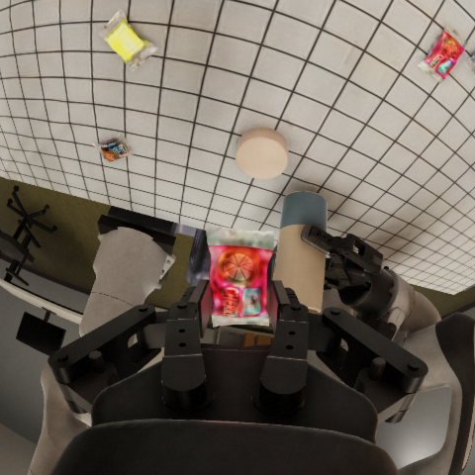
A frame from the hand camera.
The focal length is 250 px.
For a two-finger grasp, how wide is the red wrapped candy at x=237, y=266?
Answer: about 3.6 cm
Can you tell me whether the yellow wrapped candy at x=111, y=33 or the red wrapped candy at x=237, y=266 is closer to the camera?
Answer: the red wrapped candy
